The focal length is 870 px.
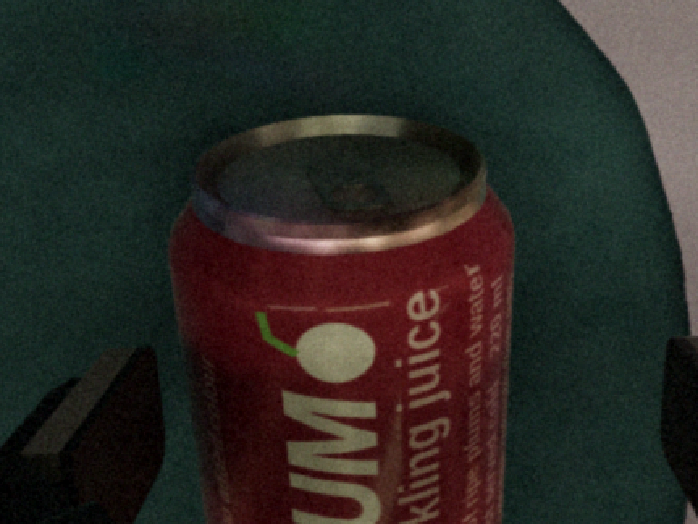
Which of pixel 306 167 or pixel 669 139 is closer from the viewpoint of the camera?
pixel 306 167

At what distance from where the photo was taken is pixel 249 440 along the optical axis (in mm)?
143

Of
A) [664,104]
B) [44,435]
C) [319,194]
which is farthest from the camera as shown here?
[664,104]

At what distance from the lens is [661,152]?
17.2 centimetres

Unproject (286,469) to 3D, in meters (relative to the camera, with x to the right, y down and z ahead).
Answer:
(-0.010, 0.034, 0.142)

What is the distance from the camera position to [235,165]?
15.4cm

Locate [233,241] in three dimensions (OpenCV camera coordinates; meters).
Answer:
(-0.018, -0.003, 0.134)

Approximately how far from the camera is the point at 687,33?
0.16 meters

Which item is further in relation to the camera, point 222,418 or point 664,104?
point 664,104

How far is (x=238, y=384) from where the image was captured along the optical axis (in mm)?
139

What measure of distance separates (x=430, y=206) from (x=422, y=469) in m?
0.04

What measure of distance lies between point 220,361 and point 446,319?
3.7 cm

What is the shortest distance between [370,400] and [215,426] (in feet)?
0.10

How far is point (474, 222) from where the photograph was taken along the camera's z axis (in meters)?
0.14

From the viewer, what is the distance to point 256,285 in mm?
131

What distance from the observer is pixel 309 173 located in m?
0.15

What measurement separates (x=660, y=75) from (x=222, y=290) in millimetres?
96
